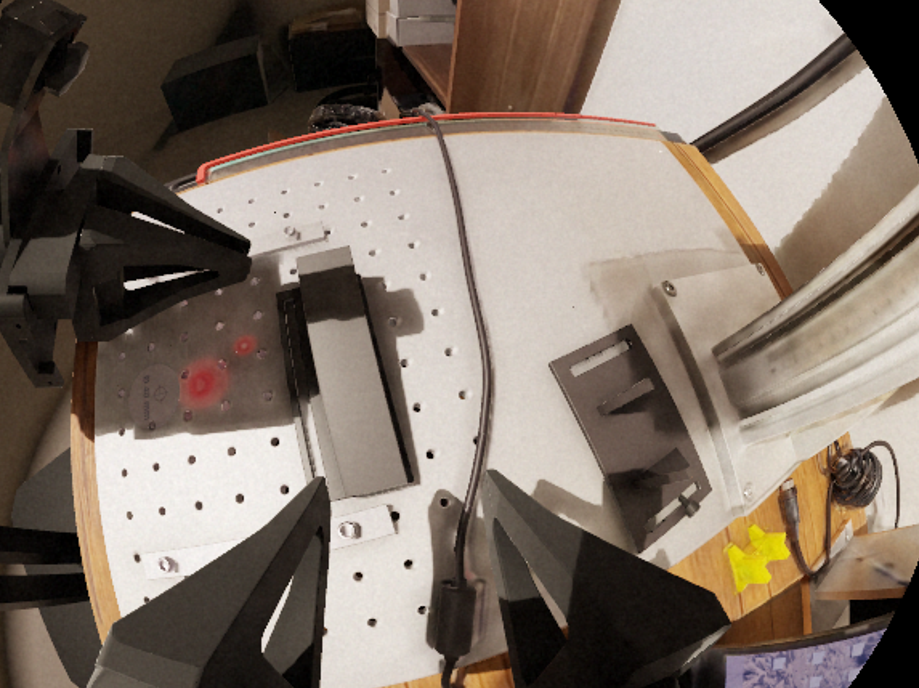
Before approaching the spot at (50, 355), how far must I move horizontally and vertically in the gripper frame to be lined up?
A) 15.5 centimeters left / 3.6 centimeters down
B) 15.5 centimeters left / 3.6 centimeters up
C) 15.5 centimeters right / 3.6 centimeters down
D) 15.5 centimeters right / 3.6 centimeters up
B) 15.5 centimeters left / 3.6 centimeters up
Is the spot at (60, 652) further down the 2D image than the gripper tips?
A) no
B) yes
B) yes
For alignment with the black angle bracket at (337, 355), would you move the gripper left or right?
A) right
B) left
B) left
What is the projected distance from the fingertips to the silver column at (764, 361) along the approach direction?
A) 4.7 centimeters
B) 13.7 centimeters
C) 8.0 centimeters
A) 4.7 centimeters
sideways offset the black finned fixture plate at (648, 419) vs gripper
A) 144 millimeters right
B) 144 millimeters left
A) 144 millimeters right
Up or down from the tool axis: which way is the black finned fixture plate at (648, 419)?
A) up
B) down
B) down
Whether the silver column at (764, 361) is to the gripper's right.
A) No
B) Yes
B) Yes
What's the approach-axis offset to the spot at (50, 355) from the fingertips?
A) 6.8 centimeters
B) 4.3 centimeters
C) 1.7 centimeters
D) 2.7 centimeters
D) 2.7 centimeters
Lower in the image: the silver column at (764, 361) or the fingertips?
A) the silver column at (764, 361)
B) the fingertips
B) the fingertips
